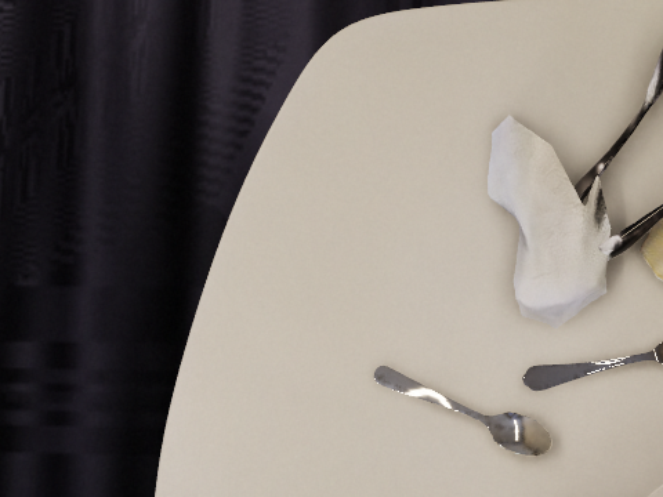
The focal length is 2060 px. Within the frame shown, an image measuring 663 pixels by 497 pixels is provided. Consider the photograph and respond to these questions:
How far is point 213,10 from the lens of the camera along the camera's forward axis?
8.880 feet

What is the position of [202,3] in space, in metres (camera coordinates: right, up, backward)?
(-0.170, 0.322, -2.711)

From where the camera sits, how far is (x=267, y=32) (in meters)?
2.691

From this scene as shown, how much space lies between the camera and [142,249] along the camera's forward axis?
265.9cm

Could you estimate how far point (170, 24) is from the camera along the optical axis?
2711 mm

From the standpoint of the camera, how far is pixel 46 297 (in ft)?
8.741

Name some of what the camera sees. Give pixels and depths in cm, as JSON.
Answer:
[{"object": "crumpled tissue", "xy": [571, 282], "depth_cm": 178.4}, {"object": "metal spoon", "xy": [525, 436], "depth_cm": 179.2}]

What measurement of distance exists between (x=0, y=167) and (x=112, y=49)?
215 millimetres

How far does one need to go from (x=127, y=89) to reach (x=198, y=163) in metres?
0.141

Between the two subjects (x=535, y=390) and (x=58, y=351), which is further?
(x=58, y=351)

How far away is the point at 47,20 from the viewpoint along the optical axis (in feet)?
8.977

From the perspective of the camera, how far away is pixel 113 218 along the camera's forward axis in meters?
2.672

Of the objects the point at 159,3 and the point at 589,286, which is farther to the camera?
the point at 159,3

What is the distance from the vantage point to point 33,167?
270.0 cm

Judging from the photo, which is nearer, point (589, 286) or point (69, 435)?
point (589, 286)

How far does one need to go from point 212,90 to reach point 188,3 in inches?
4.89

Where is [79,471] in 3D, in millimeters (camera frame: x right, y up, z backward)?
(-320, -283, -2615)

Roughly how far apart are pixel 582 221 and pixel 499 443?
0.206 m
